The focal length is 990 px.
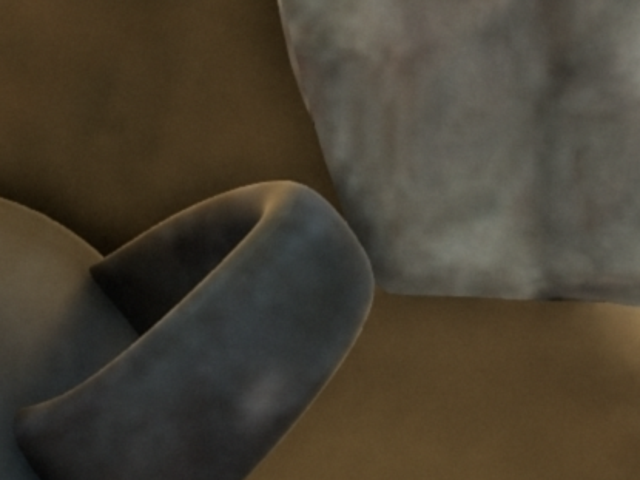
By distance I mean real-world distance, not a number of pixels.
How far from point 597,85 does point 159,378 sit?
0.237 feet

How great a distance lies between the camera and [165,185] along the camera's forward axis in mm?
150

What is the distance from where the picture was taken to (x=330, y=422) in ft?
0.527

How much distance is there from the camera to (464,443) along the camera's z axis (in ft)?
0.536

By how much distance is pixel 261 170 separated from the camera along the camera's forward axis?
0.494ft

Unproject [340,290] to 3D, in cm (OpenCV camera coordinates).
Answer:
(0.2, 0.4, 8.4)

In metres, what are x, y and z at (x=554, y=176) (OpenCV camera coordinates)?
(0.027, -0.007, 0.121)

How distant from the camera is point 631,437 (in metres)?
0.165

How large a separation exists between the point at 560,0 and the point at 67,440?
0.080 m

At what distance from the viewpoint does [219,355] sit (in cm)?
7.4

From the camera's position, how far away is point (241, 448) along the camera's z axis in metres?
0.075

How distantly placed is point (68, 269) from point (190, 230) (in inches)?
0.78

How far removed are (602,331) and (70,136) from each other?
0.288 feet

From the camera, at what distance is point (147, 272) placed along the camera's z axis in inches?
5.08

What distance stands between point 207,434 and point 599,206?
64mm

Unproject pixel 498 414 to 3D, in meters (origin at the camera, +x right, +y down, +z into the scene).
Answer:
(0.028, 0.028, 0.163)

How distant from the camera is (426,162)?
0.113 m
